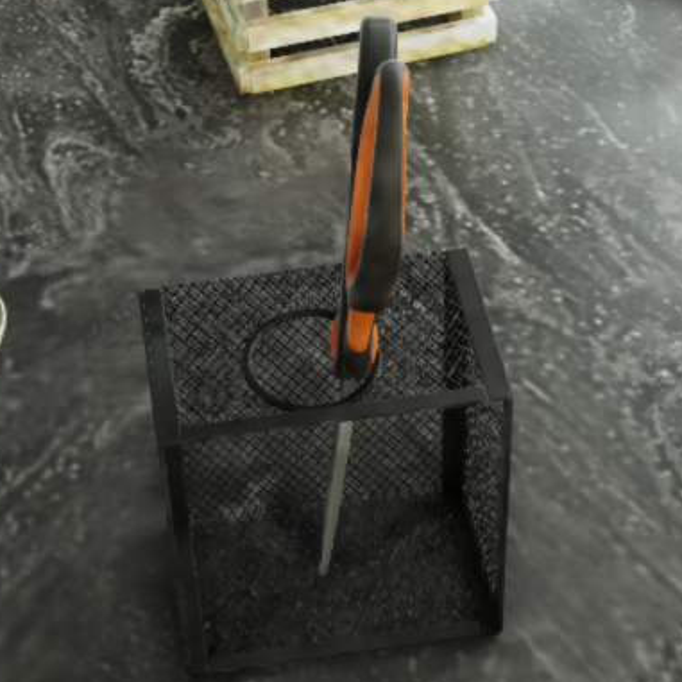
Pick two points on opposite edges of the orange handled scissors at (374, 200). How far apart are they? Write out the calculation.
Physical span: about 10.0 cm
Opposite edges: (358, 381), (392, 19)
Span in pixels = sqrt((392 - 358)^2 + (381 - 19)^2) = 364 px
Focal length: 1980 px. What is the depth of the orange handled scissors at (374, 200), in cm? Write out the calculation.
Distance = focal length * physical span / span in pixels = 1980 * 10.0 / 364 = 54.4 cm
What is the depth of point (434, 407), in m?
0.530
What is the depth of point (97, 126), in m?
0.793
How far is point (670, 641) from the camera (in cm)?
59.7
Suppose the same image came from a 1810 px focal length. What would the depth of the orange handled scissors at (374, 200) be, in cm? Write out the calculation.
Distance = focal length * physical span / span in pixels = 1810 * 10.0 / 364 = 49.7 cm
